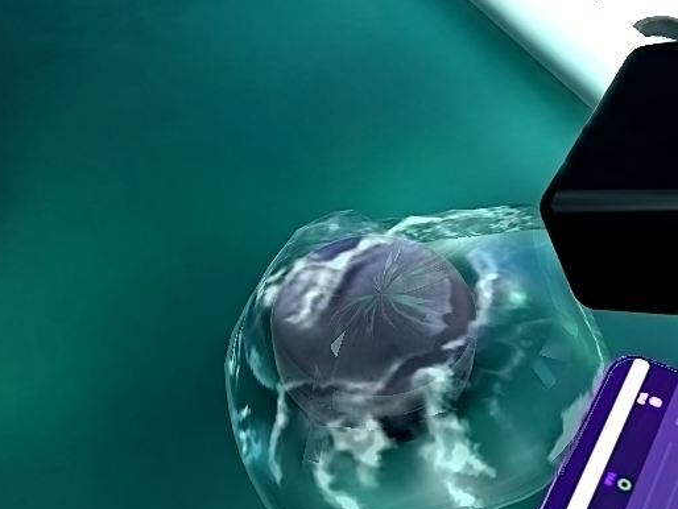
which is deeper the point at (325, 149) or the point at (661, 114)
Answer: the point at (325, 149)
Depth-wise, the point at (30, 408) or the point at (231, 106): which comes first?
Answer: the point at (30, 408)
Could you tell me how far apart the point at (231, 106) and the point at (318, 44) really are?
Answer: 4.6 centimeters
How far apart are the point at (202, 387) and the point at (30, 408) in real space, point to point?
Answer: 4.8 centimeters
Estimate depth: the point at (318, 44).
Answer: 36.1 centimeters
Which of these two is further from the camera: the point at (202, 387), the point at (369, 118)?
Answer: the point at (369, 118)
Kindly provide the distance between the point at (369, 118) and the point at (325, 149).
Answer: 2.2 centimeters
